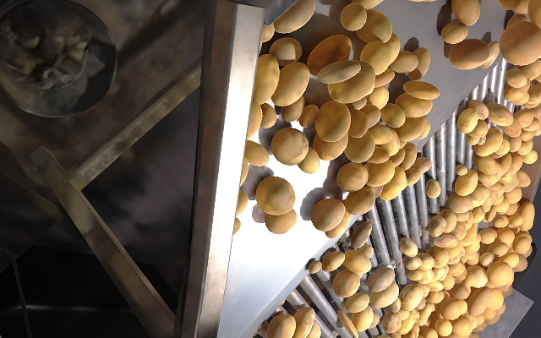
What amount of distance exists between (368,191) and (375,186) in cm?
3.1

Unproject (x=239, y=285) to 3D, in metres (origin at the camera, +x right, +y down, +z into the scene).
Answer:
(-0.038, 0.143, 0.501)

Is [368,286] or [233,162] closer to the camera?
[233,162]

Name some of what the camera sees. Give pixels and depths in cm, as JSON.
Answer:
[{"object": "round tan potato", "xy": [342, 286], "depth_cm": 65.1}, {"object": "brown potato", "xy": [384, 280], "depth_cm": 75.5}]

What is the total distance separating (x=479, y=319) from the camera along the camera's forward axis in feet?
4.584

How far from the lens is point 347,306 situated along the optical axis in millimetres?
736

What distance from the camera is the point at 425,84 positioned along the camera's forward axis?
501 mm

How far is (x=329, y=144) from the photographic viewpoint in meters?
0.457

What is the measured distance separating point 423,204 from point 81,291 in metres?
0.774

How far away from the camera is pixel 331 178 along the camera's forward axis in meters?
0.531

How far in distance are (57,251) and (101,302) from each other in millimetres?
195

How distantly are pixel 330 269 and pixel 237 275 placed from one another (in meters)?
0.169

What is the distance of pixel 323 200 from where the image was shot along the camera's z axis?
0.519 m

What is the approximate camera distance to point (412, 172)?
63.5cm

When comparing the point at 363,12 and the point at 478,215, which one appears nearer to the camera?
the point at 363,12

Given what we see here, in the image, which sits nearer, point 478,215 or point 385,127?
point 385,127

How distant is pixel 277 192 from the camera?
42.7cm

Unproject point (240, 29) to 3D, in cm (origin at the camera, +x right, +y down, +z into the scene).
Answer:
(-2.1, -9.9, 29.1)
